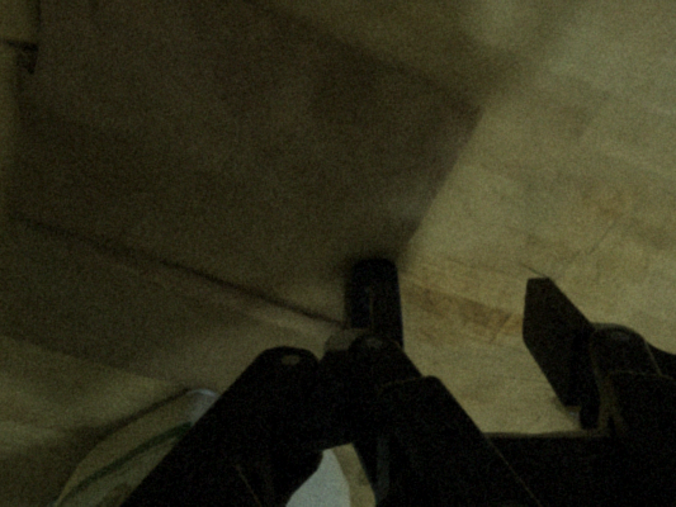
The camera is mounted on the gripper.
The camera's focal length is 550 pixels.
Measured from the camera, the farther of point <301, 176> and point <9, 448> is point <9, 448>.
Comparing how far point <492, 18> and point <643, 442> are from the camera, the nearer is point <643, 442>.
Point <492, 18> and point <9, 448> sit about 375 mm from each other.
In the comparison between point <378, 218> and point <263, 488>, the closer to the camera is point <263, 488>.
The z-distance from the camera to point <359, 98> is 209 mm.
